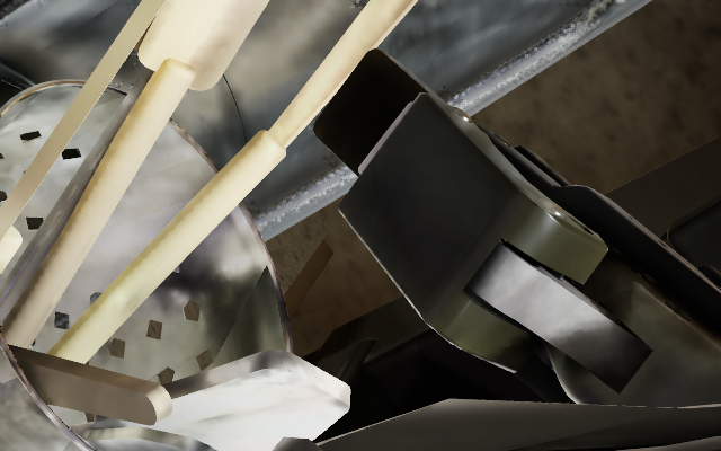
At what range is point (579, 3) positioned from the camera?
81.8 centimetres

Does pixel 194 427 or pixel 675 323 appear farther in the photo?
pixel 194 427

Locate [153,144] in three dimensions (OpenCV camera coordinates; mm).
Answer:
(-58, -22, 748)

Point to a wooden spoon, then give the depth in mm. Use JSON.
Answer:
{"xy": [219, 199], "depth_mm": 738}

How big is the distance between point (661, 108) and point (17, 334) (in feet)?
1.204

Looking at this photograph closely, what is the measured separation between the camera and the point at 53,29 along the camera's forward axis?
3.011 feet

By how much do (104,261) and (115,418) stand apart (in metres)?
0.128

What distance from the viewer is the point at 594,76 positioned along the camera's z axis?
1.038 meters

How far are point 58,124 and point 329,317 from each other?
1.457 feet

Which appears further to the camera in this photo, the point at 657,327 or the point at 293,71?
the point at 293,71

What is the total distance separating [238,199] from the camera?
74.0 cm

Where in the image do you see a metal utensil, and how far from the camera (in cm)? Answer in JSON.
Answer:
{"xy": [41, 249], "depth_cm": 73.4}

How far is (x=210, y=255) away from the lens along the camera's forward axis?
76.0 cm

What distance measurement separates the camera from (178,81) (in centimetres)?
71.2

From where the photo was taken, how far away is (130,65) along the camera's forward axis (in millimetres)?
929

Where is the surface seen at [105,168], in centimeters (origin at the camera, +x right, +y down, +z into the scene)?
(-6.9, -1.5, 72.4)

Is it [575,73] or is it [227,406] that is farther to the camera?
[575,73]

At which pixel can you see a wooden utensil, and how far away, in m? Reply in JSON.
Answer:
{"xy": [7, 240], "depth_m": 0.720}

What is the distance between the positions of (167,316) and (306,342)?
37.9 centimetres

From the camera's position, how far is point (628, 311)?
45.0 cm
